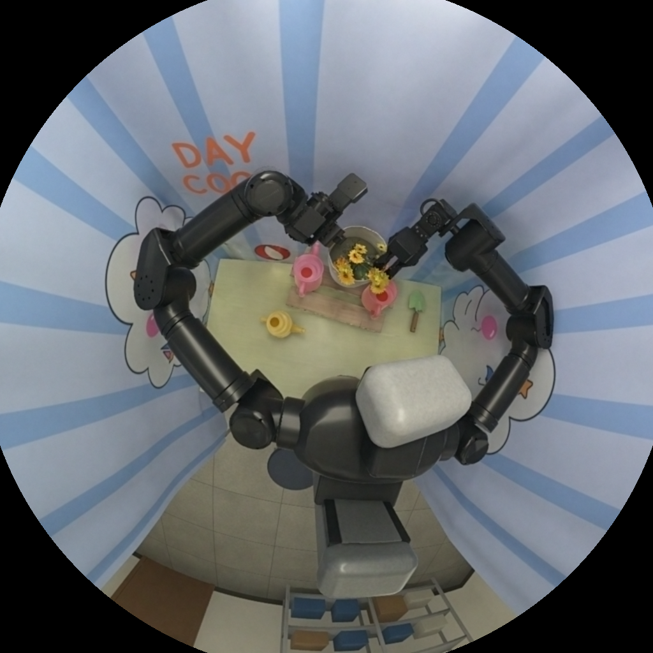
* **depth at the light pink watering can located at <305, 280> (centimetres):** 74.4
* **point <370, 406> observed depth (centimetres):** 28.4
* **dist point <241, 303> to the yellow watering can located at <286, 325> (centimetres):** 25.8
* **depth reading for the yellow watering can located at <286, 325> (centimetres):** 86.7
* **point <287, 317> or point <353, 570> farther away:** point <287, 317>
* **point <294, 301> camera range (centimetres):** 94.5
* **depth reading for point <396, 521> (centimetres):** 32.8
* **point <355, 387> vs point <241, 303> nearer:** point <355, 387>
